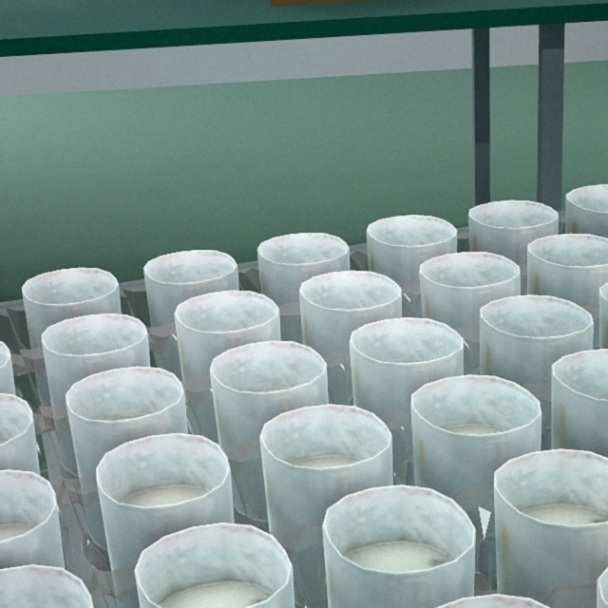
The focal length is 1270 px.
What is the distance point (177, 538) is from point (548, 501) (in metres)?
0.079

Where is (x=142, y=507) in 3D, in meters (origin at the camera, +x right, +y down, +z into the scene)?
(-0.031, 0.040, 0.248)

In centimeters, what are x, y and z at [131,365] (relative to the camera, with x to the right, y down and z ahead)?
(-4.4, 1.6, 32.4)

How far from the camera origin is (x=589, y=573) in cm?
23.6

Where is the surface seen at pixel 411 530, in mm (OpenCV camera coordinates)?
(21, 45, 252)

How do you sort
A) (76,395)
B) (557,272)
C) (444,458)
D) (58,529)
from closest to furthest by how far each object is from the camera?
(58,529) → (444,458) → (76,395) → (557,272)

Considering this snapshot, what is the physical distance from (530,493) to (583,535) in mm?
29

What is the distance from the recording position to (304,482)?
260mm

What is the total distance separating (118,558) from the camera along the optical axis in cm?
25.8

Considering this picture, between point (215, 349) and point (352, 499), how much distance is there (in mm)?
93

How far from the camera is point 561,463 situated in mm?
260

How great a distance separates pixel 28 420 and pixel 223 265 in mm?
109

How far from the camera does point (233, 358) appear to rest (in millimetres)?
318

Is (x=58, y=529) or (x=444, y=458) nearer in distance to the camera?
(x=58, y=529)

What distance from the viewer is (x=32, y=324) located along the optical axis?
1.184 feet

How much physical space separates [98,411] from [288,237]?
111 millimetres

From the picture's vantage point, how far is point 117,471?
272 mm

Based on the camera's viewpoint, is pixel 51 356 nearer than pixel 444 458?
No

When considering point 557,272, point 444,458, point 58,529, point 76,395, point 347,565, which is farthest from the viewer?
point 557,272

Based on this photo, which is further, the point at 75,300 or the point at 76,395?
the point at 75,300

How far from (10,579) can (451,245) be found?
0.655 ft

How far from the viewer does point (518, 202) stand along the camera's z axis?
1.379ft

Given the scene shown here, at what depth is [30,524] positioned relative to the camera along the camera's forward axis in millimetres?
267
